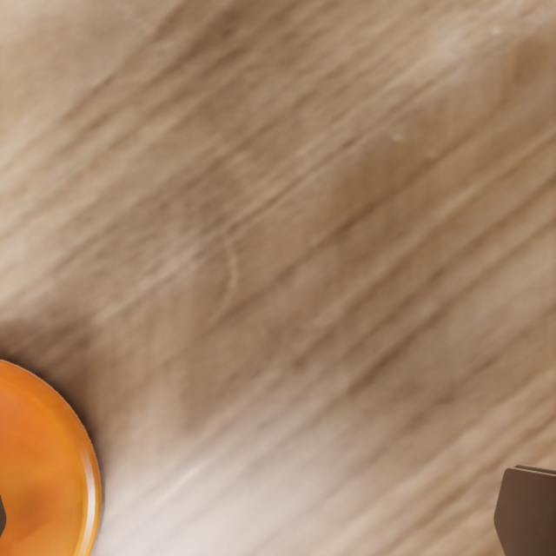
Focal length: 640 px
Q1. How much does the wrist need to advance for the fingertips to be even with pixel (517, 29)?
(A) 0.031 m
(B) 0.086 m
(C) 0.019 m
(D) 0.052 m
A1. B

Q2. My fingers need to get to pixel (129, 47). Left or right, up or down, forward or back, by how much each?
(A) right by 0.029 m, then up by 0.050 m, then forward by 0.082 m
(B) right by 0.029 m, then down by 0.050 m, then forward by 0.082 m
(C) left by 0.029 m, then up by 0.050 m, then forward by 0.082 m
(D) left by 0.029 m, then down by 0.050 m, then forward by 0.082 m
A2. C

Q3. Please give the three-axis offset from the jaws to pixel (29, 169).
(A) left by 0.051 m, then down by 0.027 m, then forward by 0.067 m
(B) left by 0.051 m, then up by 0.027 m, then forward by 0.067 m
(C) right by 0.051 m, then down by 0.027 m, then forward by 0.067 m
(D) right by 0.051 m, then up by 0.027 m, then forward by 0.067 m
A3. B

Q4. how much do we translate the arm in the plane perpendicular to the gripper's axis to target pixel (517, 29)
(A) right by 0.059 m, then up by 0.054 m
(B) left by 0.059 m, then up by 0.054 m
(C) left by 0.059 m, then down by 0.054 m
(D) right by 0.059 m, then down by 0.054 m
A4. A

